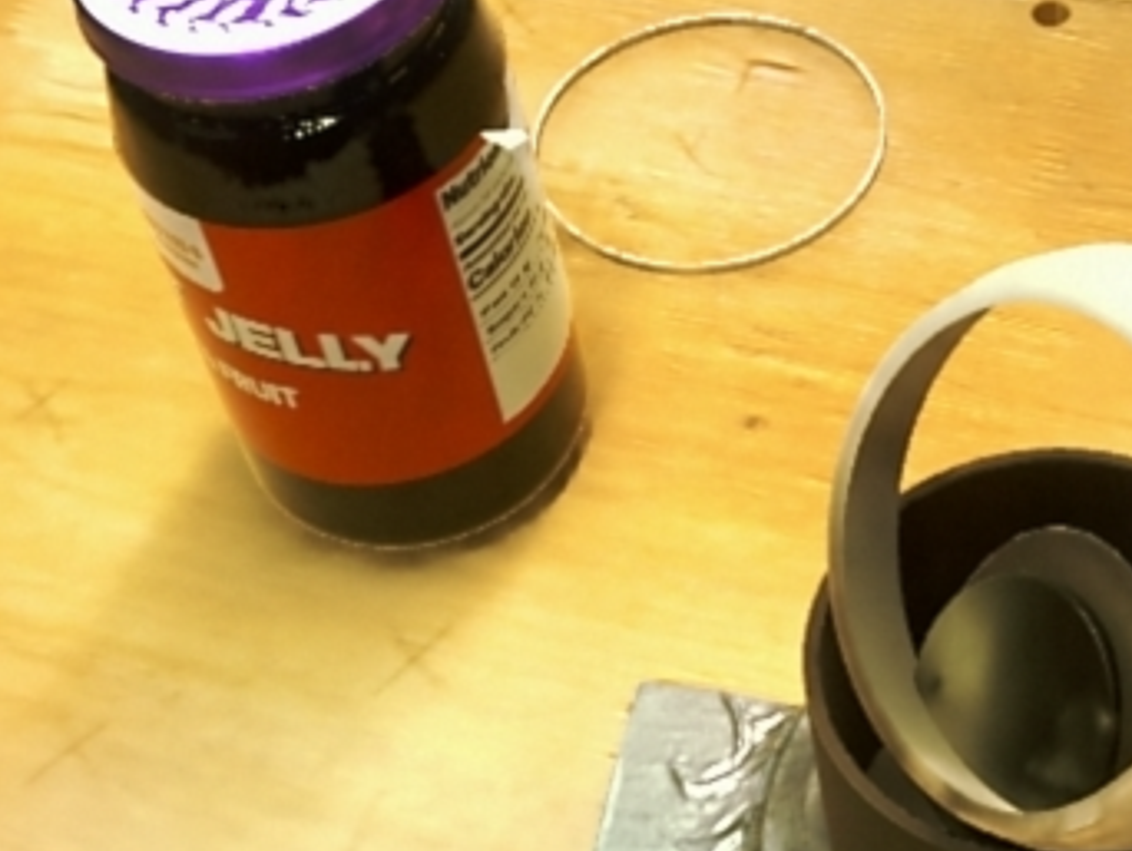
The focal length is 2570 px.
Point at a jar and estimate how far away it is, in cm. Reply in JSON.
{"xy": [349, 273], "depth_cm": 44.2}
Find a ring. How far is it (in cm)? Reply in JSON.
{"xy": [1080, 697], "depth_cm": 37.6}
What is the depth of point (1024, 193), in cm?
55.3
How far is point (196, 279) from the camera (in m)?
0.452
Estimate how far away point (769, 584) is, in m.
0.496
